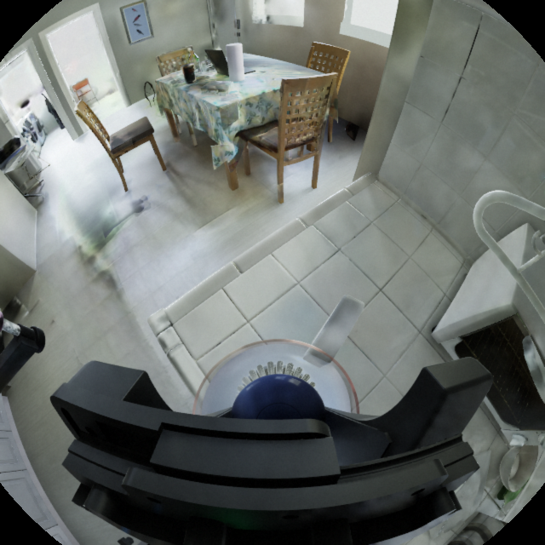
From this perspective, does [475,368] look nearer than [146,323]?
Yes

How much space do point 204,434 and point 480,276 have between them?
0.464 meters

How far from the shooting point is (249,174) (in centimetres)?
183.0

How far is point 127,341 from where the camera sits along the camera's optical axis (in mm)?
1247

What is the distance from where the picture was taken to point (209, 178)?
1833 mm

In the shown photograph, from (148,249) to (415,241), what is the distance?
1.621m

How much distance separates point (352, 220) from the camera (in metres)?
0.478

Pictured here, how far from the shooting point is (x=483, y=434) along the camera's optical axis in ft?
0.857

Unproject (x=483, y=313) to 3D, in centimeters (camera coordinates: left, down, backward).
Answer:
(-27.9, 5.5, -22.3)

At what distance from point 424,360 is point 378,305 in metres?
0.139

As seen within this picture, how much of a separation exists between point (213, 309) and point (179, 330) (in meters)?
0.072

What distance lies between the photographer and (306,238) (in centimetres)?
45.9

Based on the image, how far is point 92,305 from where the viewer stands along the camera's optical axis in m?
1.345

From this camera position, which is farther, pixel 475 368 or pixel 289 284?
pixel 289 284

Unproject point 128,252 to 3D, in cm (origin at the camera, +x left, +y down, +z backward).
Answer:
(106.8, -14.8, -152.9)

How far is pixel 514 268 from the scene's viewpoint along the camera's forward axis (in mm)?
104

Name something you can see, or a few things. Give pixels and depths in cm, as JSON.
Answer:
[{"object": "laptop", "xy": [219, 55], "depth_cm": 113.6}, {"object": "dining chair", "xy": [272, 141], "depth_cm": 133.3}, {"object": "paper towels", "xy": [236, 50], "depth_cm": 102.7}, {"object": "clothes hanger", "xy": [505, 198], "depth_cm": 8.4}]
